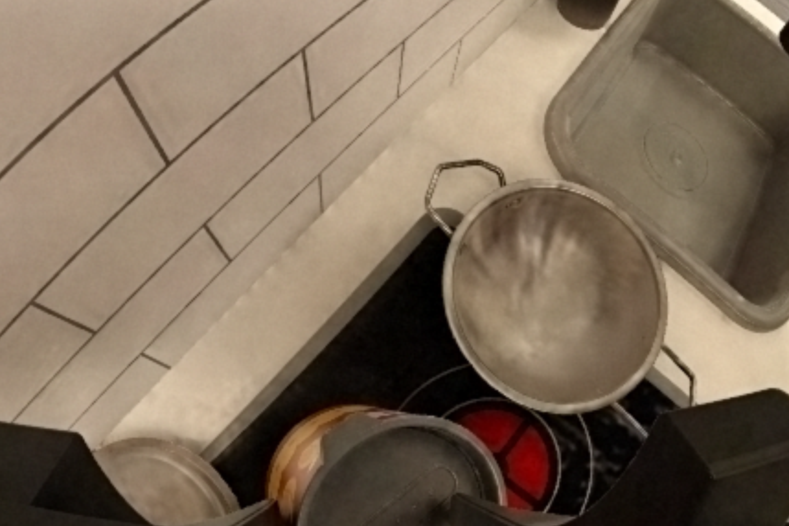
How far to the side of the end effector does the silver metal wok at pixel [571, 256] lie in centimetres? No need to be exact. right: 10 cm
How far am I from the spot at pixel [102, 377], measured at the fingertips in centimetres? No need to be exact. 10 cm
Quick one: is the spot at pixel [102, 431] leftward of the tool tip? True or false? true
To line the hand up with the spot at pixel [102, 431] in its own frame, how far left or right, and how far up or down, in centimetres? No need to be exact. left: 11 cm; down: 2 cm
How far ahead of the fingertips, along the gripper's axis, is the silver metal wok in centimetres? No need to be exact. 10 cm
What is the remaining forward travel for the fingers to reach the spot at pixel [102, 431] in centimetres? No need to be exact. 5 cm
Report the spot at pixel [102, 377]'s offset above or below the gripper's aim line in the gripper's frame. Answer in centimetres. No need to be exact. up: 2 cm
